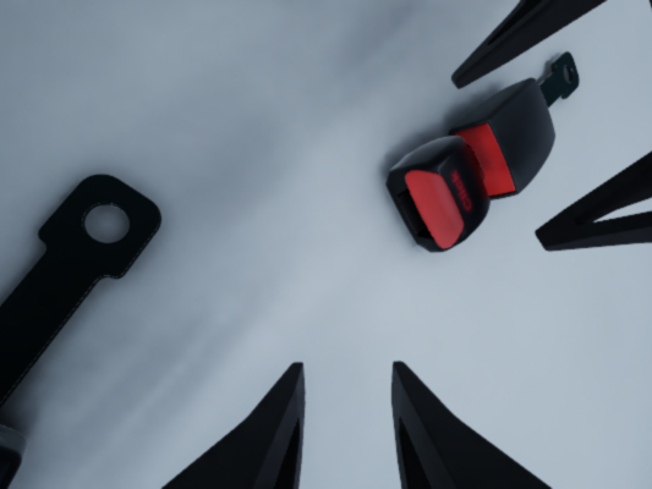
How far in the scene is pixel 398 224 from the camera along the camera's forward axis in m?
0.208

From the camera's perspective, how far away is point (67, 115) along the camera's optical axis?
135mm

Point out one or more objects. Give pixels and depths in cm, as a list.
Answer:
- black seat belt buckle (504,130): 20.2 cm
- black buckle extender (416,185): 18.5 cm

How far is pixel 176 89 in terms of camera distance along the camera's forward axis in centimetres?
15.3

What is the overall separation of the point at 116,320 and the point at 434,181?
0.148 m

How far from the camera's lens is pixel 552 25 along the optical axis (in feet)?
0.352

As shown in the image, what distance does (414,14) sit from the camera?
21.5cm

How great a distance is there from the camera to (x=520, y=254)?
262 mm

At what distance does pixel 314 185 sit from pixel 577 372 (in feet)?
0.889

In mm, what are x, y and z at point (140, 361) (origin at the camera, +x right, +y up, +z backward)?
(-70, -44, -145)

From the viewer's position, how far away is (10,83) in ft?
0.420

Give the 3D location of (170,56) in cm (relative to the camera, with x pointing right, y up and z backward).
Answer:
(-6.1, 7.4, -15.2)

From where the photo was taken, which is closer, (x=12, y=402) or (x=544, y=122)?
(x=12, y=402)

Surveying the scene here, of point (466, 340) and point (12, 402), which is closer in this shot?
point (12, 402)

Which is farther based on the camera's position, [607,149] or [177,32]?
[607,149]

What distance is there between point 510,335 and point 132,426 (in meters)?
0.228

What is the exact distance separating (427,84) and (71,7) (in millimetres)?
171

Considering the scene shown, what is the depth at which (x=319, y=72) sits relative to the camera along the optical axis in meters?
0.185
